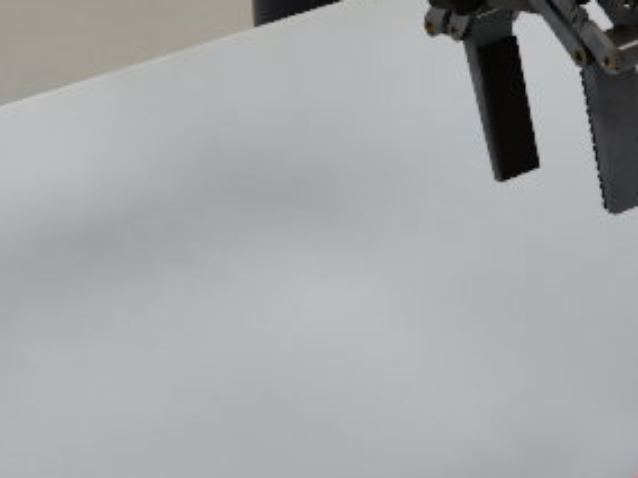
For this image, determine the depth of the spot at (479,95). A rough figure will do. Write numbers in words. One hundred sixteen centimetres
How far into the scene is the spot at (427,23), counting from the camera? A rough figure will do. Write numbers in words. One hundred seventeen centimetres
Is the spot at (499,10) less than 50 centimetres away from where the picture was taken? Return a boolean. False
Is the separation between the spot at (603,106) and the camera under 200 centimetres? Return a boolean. True
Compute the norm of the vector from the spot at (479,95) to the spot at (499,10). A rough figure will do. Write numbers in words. Four centimetres
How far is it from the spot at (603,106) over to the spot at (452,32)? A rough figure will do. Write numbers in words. Ten centimetres
